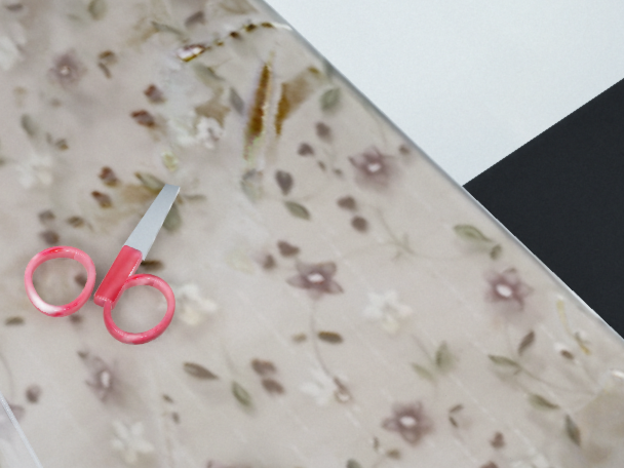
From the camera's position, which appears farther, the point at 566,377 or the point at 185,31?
the point at 185,31

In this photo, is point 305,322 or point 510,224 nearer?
point 305,322

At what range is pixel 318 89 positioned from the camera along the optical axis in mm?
799

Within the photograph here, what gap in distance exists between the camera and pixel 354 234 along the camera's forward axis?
30.37 inches

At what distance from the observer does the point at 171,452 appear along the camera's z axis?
72.6 cm

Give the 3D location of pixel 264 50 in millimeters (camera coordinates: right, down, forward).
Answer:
(-13, -48, 805)

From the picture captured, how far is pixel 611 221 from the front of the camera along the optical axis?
136.8 cm

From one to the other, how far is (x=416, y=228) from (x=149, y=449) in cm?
9.7

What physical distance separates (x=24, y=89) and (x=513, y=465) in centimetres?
16.3

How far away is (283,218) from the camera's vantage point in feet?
2.533

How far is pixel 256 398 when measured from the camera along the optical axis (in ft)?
2.420

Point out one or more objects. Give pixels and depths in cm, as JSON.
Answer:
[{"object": "small red handled scissors", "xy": [162, 204], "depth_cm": 76.5}]

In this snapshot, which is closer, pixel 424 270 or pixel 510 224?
pixel 424 270

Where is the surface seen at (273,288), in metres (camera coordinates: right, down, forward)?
(-0.010, 0.014, 0.758)

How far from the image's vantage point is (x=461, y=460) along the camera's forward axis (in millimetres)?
733

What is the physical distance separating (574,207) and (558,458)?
0.640m

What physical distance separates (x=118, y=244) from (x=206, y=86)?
0.057m

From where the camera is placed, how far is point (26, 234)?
76.0cm
